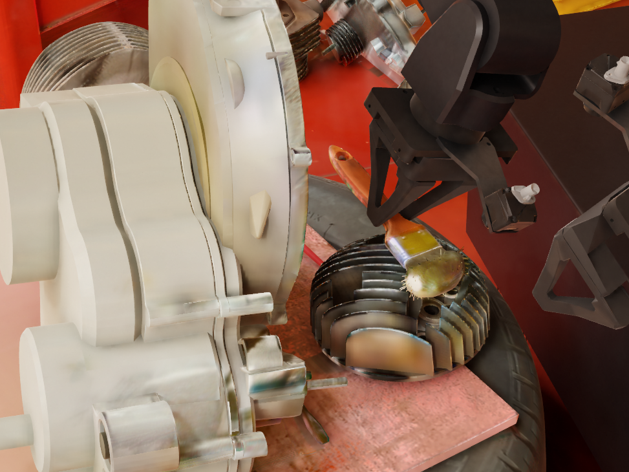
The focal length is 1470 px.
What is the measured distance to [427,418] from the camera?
104.3cm

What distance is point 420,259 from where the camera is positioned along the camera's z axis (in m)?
1.051

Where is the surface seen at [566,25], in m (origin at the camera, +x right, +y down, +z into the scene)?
(0.254, -0.212, 1.472)

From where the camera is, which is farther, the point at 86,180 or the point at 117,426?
the point at 86,180

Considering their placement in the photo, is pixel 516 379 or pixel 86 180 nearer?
pixel 86 180

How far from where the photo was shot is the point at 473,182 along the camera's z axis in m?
1.049

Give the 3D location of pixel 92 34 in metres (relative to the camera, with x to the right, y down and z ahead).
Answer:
(-0.165, -0.150, 1.095)

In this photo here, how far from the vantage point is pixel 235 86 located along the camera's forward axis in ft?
2.909

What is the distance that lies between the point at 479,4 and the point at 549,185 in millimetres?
345

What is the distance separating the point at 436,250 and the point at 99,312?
284 mm

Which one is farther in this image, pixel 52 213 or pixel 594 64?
pixel 52 213

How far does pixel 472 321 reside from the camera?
3.522 feet

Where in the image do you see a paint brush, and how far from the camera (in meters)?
(440,265), 1.036 meters

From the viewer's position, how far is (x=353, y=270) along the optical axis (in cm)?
108.7

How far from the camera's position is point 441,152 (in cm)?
100.7

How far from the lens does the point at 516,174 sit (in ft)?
4.450

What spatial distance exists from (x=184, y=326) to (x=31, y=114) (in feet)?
0.570

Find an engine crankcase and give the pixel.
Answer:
[172, 131]

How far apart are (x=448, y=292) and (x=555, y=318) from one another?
221 millimetres
